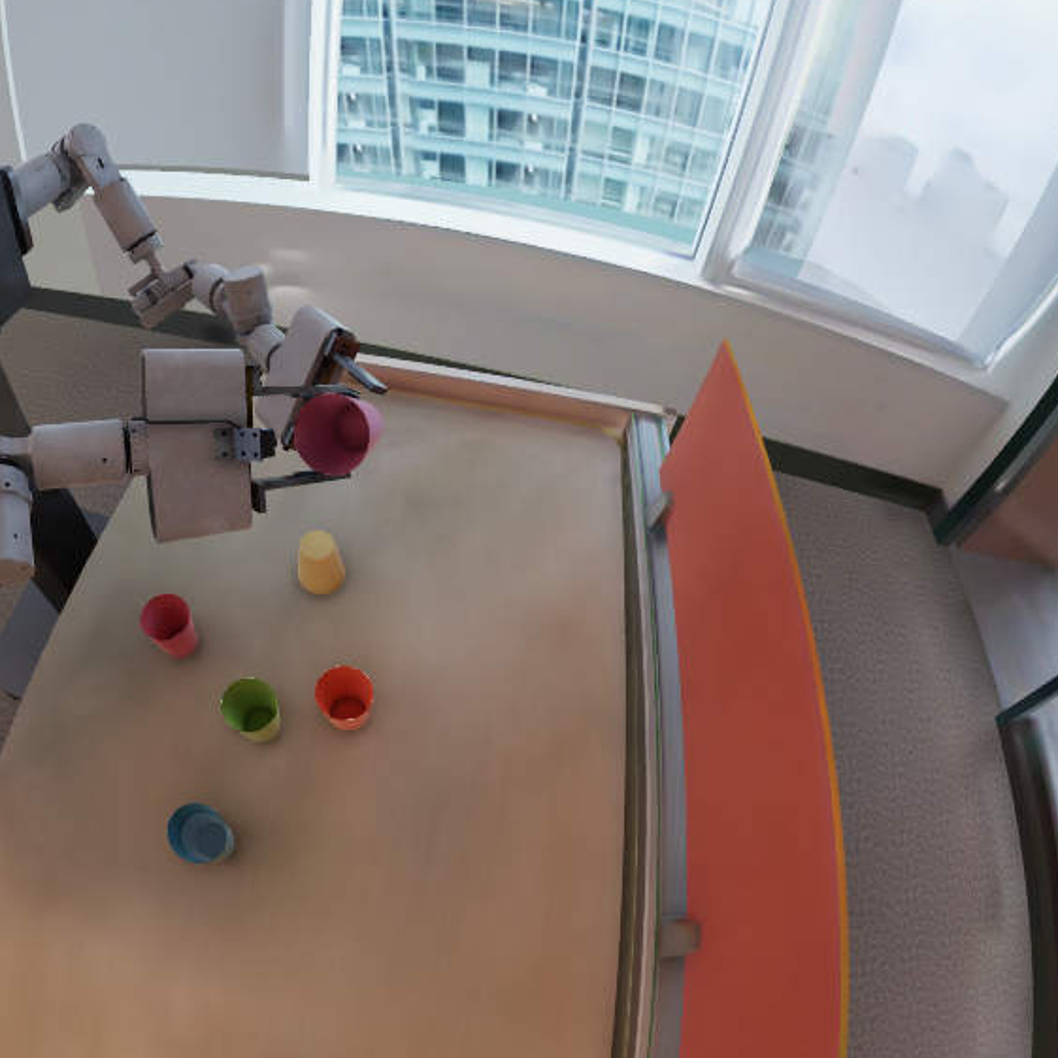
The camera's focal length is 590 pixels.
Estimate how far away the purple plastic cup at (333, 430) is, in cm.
55.5
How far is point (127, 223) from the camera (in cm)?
82.7
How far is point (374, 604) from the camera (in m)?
0.881
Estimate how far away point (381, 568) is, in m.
0.927
